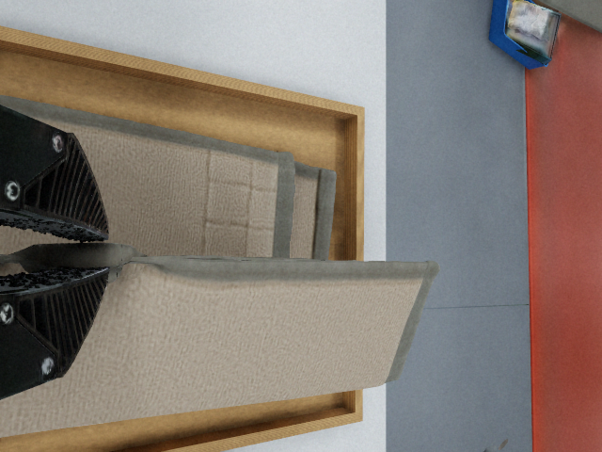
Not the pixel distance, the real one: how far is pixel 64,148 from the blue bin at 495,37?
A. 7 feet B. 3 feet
A. 7 feet
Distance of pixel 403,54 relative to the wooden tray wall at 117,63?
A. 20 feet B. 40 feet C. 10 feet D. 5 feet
D. 5 feet
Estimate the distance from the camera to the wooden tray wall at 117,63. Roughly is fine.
1 foot
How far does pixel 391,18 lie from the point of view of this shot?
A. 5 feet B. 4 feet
A. 5 feet
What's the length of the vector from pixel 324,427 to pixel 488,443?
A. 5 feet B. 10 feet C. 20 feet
A. 5 feet
